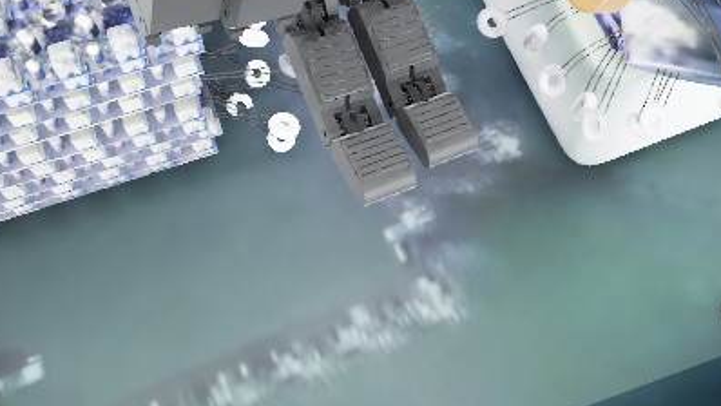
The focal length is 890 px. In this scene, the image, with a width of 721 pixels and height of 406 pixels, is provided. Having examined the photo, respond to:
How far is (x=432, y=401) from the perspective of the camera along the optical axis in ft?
1.618

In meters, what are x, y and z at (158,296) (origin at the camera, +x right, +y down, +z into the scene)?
(-0.114, 0.053, 0.519)

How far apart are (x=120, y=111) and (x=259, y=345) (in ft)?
0.488

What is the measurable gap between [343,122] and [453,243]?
176 millimetres

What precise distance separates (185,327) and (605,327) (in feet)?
0.780

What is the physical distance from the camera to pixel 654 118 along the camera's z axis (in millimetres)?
501

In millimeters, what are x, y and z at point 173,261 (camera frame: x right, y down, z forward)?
(-108, 34, 526)

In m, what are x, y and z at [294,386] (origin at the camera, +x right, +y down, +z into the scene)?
(-0.036, 0.100, 0.498)

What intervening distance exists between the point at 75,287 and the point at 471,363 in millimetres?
229

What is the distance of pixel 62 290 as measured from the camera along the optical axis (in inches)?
20.53

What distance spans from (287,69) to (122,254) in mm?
156

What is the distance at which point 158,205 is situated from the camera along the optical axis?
1.768 feet

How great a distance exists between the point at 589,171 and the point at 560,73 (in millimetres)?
117

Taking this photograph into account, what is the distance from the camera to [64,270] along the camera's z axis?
0.526m

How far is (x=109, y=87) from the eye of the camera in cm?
45.1

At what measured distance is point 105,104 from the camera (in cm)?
46.1

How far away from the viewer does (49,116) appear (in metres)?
0.451

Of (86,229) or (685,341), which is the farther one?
(86,229)

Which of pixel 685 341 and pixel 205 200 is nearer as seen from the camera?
pixel 685 341

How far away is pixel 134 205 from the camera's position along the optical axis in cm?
53.9
